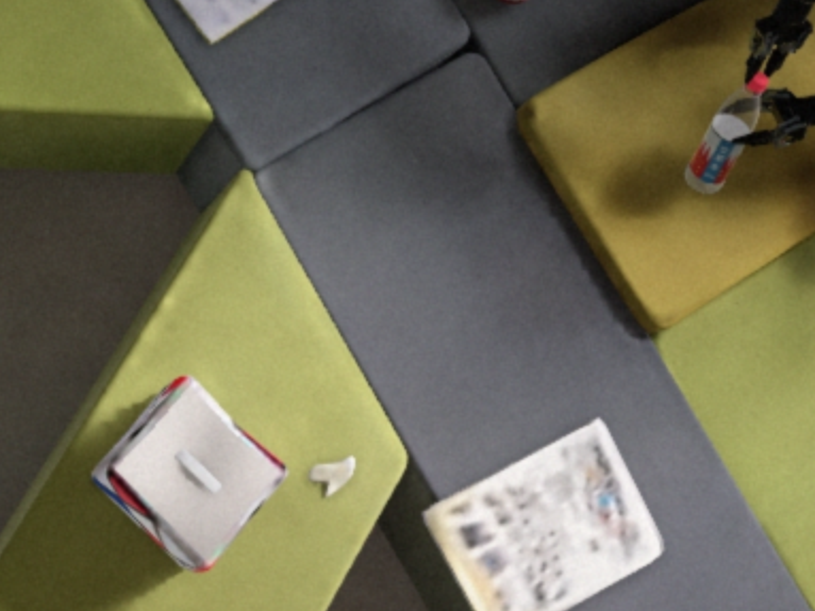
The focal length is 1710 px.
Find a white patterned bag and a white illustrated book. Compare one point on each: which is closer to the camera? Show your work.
White patterned bag: pixel (192, 507), depth ≈ 240.5 cm
White illustrated book: pixel (586, 497), depth ≈ 277.8 cm
Comparison: 240.5 < 277.8
Answer: white patterned bag
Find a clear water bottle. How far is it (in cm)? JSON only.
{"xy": [741, 105], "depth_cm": 267.4}
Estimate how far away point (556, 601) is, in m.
2.74
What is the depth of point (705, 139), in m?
2.75
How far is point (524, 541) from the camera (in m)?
2.74
